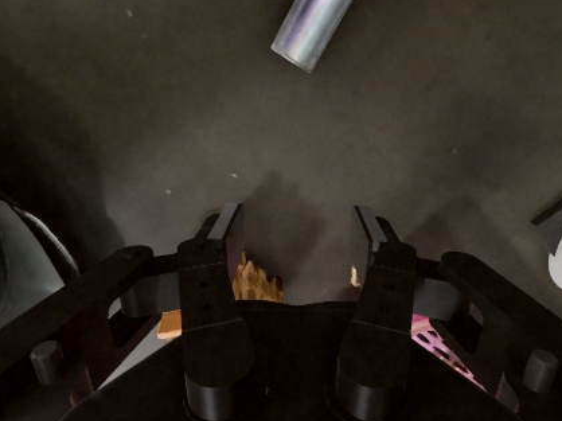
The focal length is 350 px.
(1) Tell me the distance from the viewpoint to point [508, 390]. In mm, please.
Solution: 73
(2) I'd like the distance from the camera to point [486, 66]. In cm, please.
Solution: 25.9
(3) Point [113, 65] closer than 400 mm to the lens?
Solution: Yep
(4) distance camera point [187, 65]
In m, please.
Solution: 0.242
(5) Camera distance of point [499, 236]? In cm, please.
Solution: 33.5
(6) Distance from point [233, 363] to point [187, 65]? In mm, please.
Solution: 226
